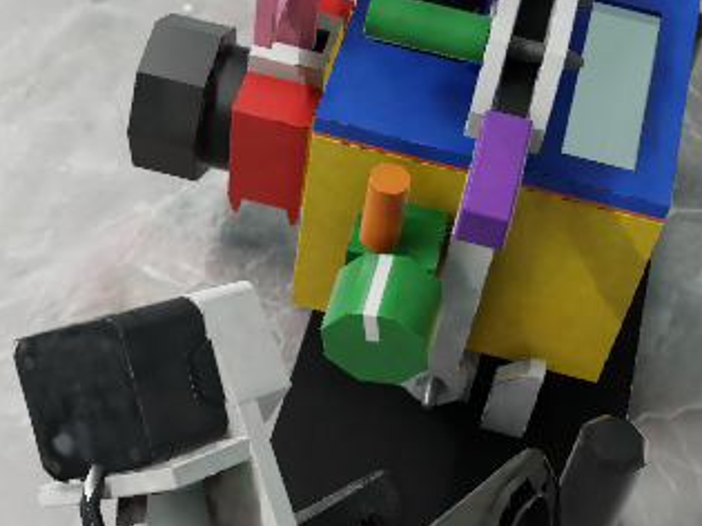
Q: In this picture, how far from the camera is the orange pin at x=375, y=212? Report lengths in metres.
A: 0.452
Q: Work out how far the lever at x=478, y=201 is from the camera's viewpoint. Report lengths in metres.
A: 0.400
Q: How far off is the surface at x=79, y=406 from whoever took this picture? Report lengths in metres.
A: 0.299
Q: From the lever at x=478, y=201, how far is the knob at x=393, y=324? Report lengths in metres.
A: 0.060
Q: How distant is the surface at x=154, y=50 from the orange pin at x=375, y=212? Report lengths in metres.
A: 0.114
